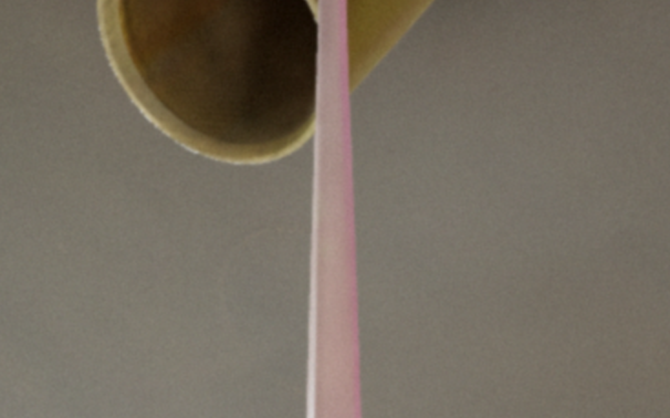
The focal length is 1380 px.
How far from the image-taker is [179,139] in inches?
17.07

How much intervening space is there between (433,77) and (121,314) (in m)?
0.240

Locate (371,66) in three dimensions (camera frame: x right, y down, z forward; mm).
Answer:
(11, -45, 433)

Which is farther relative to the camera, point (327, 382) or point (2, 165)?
point (2, 165)

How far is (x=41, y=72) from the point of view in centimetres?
63.4

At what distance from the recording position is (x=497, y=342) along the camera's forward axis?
60.2cm

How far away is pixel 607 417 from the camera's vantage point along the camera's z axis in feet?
1.962

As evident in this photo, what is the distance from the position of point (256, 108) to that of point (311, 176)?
15.0 centimetres

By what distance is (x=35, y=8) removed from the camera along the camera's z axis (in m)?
0.614

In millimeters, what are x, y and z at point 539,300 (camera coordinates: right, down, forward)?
(86, 39, 580)

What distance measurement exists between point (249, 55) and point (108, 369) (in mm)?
306

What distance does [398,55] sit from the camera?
0.545 metres

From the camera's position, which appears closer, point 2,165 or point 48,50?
point 48,50

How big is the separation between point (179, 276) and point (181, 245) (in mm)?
20

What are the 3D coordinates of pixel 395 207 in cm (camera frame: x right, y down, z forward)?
(2.6, -0.1, 58.6)

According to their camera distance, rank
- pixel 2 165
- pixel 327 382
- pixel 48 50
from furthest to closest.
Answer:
pixel 2 165 > pixel 48 50 > pixel 327 382

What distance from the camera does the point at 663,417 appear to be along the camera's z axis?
585 millimetres

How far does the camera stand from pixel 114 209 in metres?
0.661

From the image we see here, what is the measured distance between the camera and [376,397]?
65.3 cm

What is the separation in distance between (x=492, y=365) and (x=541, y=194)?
0.320 feet

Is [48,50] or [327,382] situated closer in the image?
[327,382]

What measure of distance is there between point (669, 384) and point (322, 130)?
1.234 ft

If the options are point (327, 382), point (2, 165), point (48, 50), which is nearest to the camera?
point (327, 382)
